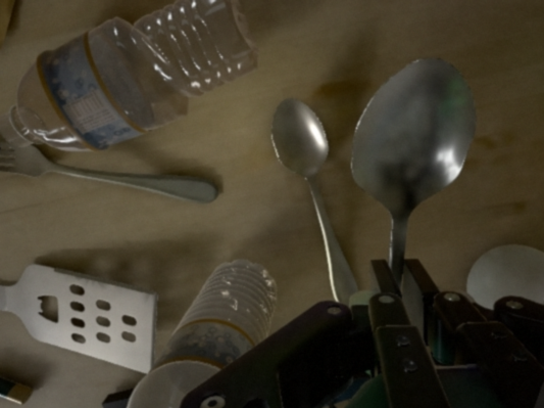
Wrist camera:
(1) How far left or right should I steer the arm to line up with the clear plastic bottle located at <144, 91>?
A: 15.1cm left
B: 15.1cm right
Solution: A
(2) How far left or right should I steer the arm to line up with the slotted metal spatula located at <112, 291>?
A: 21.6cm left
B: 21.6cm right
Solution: A
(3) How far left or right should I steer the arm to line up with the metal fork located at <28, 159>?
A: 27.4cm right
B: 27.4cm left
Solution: B
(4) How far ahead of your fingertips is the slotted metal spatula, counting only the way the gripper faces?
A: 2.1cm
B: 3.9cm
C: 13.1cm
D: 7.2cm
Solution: C
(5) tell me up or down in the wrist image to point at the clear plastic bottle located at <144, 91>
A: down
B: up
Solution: B
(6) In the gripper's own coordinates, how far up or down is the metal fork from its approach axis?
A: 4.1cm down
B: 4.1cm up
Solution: B
